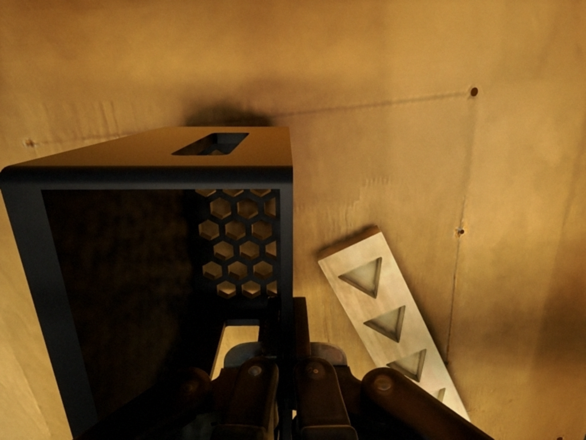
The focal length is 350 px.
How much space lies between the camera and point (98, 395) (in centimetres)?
12.0

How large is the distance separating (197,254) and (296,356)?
0.15 m

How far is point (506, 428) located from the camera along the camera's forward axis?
34.0 centimetres

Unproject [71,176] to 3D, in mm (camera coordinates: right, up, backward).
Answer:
(-59, 11, -91)

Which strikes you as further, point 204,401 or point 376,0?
point 376,0

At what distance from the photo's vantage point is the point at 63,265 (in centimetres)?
10.1

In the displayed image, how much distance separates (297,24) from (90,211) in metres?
0.17

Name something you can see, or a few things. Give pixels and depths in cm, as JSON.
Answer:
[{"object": "bare wooden block", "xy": [377, 284], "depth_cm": 26.8}, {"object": "black holder", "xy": [107, 331], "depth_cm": 12.6}]

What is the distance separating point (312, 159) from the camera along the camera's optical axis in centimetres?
24.7

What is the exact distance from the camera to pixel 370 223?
0.26m

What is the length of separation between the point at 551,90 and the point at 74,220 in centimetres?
28.4

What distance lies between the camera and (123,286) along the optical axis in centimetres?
13.8

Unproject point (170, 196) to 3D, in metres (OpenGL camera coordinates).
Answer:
(-0.069, 0.013, -0.195)

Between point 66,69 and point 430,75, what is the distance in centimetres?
23.9

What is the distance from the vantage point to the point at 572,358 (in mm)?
309

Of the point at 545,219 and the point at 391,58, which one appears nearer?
the point at 391,58

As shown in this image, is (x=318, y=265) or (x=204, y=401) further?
(x=318, y=265)

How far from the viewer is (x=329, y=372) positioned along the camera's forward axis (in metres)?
0.10
